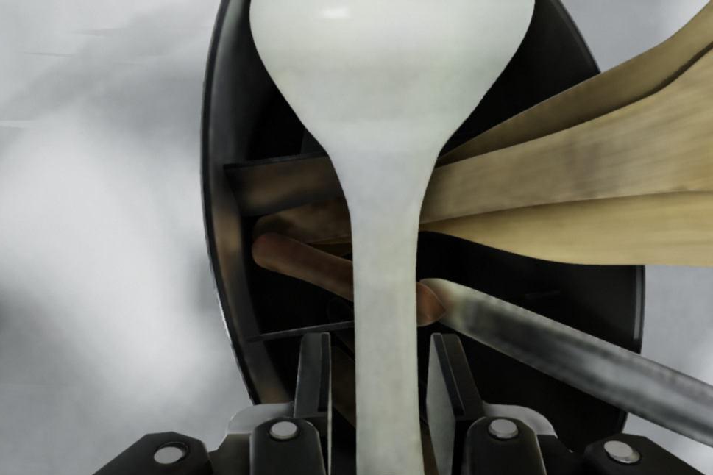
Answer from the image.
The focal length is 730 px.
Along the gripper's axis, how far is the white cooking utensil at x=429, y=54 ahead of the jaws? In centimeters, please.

8.7 cm

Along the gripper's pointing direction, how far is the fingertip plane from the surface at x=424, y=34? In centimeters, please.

8.9 cm

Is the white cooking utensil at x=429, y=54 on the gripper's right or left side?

Right

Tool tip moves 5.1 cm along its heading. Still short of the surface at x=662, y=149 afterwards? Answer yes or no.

No

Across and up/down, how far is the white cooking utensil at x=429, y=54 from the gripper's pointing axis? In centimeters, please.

Right by 1.9 cm, then up by 6.2 cm

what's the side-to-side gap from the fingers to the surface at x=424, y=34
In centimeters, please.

Right by 1.8 cm

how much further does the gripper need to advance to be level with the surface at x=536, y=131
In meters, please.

0.059 m

